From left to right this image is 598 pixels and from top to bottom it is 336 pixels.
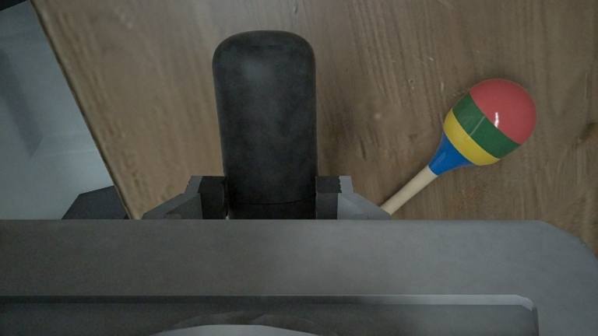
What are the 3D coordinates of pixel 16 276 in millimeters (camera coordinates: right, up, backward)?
(-78, -30, -141)

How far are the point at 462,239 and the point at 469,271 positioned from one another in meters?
0.015

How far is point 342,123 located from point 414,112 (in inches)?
2.29

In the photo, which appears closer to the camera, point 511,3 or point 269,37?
point 269,37

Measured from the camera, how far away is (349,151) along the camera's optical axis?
431 mm

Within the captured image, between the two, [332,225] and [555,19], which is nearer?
[332,225]

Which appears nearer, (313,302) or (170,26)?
(313,302)

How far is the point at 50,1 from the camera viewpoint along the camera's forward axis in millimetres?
374

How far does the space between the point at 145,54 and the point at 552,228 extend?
0.322 metres

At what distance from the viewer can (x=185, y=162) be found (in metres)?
0.437

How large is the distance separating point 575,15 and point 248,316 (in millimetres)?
371

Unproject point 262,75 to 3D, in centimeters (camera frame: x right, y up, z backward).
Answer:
(-1.3, 3.4, -18.9)

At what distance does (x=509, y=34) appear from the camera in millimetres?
384

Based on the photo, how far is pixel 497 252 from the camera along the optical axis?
15.0cm

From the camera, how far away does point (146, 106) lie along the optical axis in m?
0.413

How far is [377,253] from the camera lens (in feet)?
0.492

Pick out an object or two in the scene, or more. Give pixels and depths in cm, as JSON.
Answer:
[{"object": "colourful toy maraca", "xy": [486, 117], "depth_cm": 36.1}]

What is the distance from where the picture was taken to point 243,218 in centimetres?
21.6
